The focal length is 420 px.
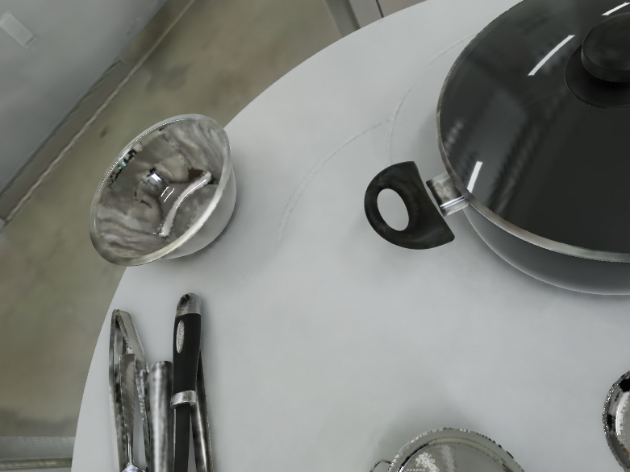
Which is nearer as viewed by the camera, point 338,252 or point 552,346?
point 552,346

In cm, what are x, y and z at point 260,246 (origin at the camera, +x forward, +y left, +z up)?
(50.3, 6.3, -1.3)

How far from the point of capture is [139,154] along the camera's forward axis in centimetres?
56.8

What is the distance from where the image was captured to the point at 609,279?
27.2 cm

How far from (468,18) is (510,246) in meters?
0.350

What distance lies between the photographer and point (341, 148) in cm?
51.3

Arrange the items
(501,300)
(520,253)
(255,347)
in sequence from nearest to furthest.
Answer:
1. (520,253)
2. (501,300)
3. (255,347)

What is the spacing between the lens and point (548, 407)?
314 mm

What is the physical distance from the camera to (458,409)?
1.119 ft

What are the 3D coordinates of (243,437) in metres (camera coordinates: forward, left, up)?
(0.414, 0.068, -0.194)

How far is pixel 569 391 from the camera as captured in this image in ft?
1.024

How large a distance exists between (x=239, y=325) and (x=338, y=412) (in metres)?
0.148

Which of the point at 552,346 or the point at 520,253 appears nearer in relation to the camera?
the point at 520,253

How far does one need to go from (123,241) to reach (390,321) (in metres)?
0.340

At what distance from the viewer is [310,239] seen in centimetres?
47.6

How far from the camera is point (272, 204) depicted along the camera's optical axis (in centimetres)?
52.2

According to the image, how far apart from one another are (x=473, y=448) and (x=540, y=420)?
0.271 ft
